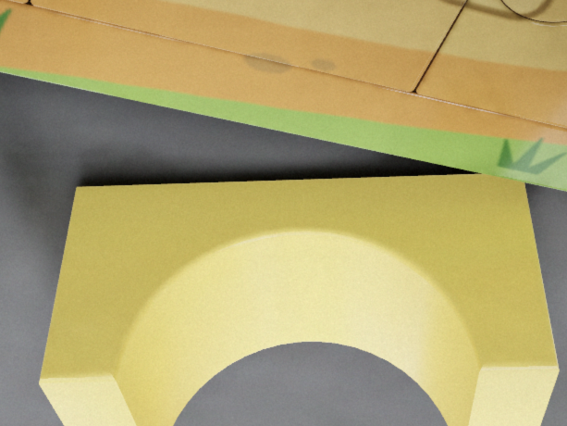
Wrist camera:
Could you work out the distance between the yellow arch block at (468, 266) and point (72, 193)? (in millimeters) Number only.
53
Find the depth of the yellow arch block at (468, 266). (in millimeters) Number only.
111
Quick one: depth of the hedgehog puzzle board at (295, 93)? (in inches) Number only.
4.0
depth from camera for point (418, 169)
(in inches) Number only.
4.7
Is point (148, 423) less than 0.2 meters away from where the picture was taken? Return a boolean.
true
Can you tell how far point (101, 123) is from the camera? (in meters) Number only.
0.115
